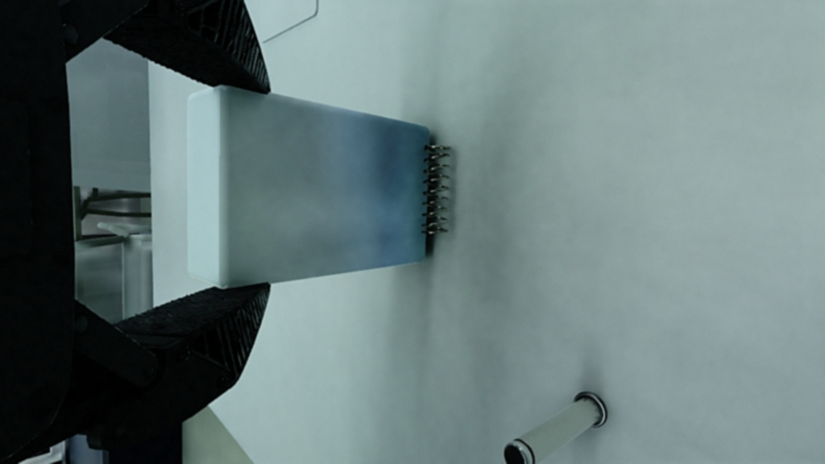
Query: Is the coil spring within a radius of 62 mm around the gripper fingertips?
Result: no
